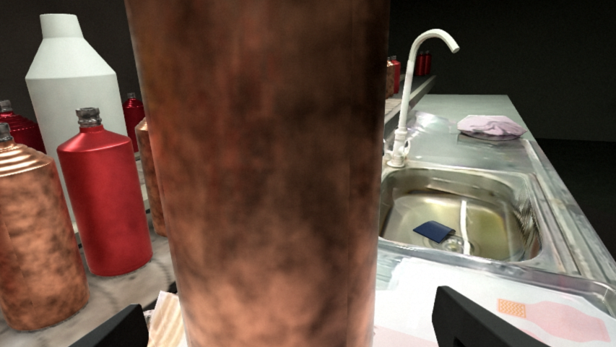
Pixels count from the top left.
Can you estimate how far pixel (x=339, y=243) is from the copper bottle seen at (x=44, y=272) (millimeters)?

Around 367 mm, point to point.

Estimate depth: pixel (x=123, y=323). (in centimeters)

Pixel (x=123, y=323) sits about 9.6 cm away.

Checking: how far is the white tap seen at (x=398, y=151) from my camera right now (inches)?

It's 36.8 in away.

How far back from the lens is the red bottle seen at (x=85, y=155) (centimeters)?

About 39.9 cm.

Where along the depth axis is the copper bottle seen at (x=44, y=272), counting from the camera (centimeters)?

Somewhere near 35.1 cm.

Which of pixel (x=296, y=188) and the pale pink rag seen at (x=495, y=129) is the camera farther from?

The pale pink rag seen at (x=495, y=129) is further away.

